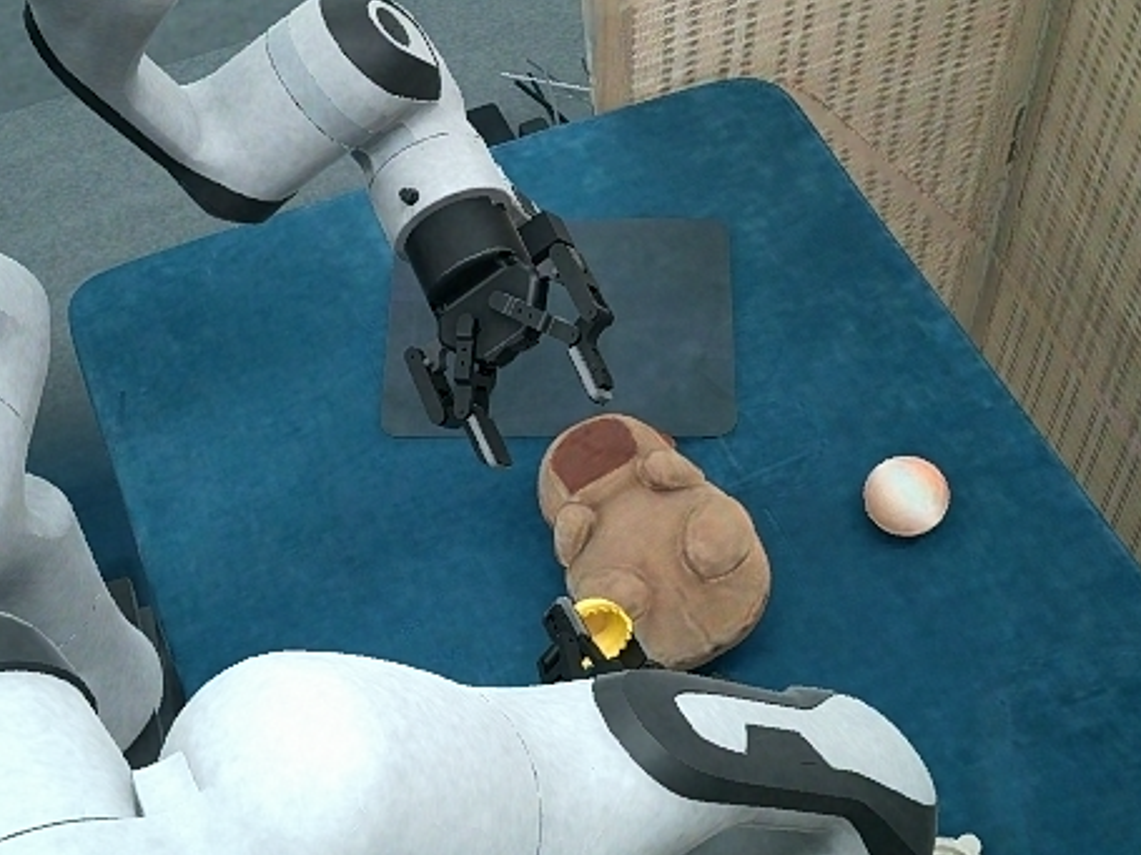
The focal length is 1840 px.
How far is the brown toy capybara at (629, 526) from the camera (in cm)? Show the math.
True size ~ 19.9 cm
Endpoints: (549, 449), (744, 637)
Apparent size = sqrt((744 - 549)**2 + (637 - 449)**2) = 271 px
Distance = focal length * true size / apparent size = 1840 * 19.9 / 271 = 135.1 cm
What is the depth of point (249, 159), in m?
1.200
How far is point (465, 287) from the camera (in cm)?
122.0
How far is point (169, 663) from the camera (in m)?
1.485
